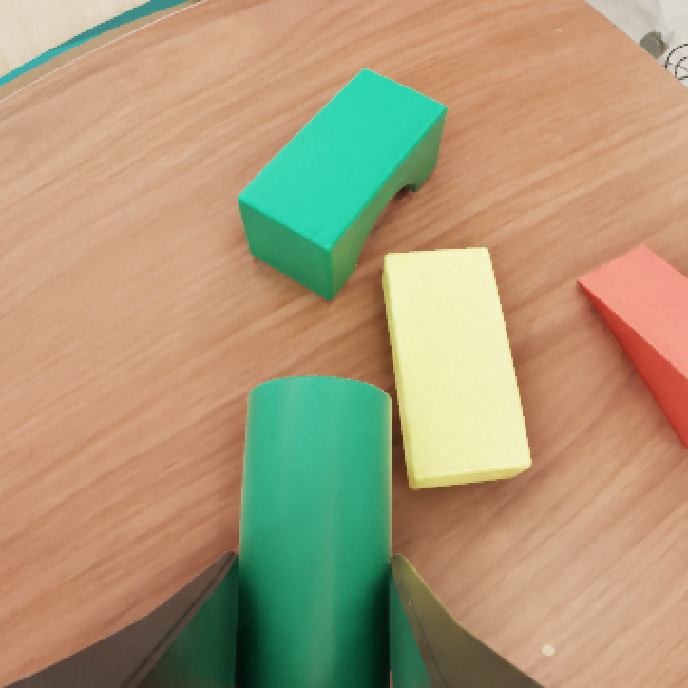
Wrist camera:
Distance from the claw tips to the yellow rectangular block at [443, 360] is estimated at 0.061 m.
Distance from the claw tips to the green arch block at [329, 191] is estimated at 0.090 m.
